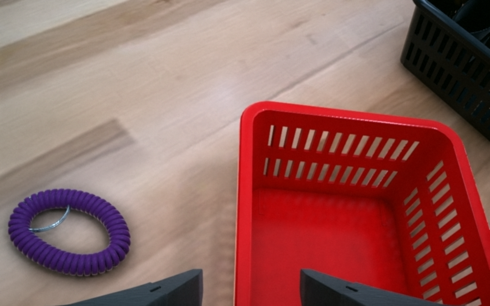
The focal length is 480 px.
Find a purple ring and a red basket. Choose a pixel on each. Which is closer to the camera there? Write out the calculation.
Purple ring: pixel (23, 217), depth ≈ 23.8 cm
Red basket: pixel (360, 243), depth ≈ 26.8 cm
Depths: 23.8 < 26.8
Answer: purple ring
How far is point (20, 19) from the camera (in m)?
0.33
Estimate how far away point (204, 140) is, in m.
0.30
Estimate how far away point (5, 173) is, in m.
0.26
